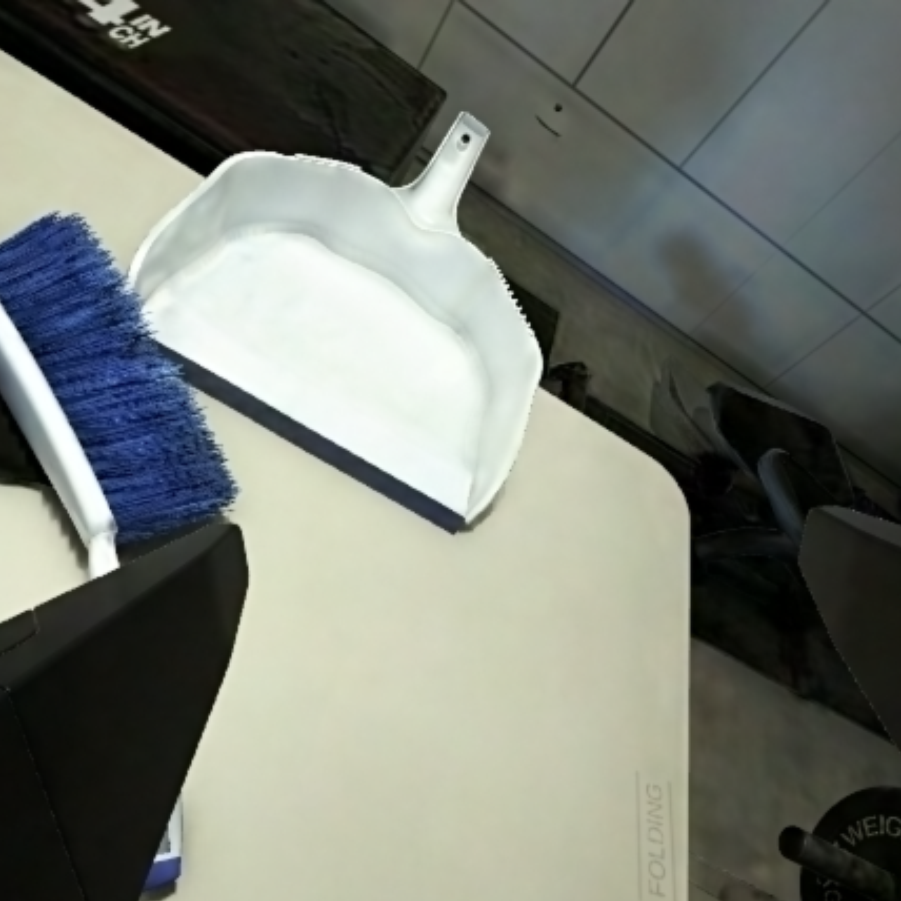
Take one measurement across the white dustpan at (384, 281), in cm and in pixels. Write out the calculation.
Actual size ≈ 24.7 cm
Endpoints: (206, 179), (540, 370)
Size in pixels = √((540 − 206)² + (370 − 179)²) = 385 px
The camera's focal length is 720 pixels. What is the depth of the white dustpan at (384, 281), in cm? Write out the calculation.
Depth = focal length × actual size / size in pixels = 720 × 24.7 / 385 = 46.2 cm
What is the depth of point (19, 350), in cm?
31.7
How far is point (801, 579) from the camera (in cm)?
181.3
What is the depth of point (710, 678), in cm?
183.0
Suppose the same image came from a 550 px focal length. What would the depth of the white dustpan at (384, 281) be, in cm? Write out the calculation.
Depth = focal length × actual size / size in pixels = 550 × 24.7 / 385 = 35.3 cm
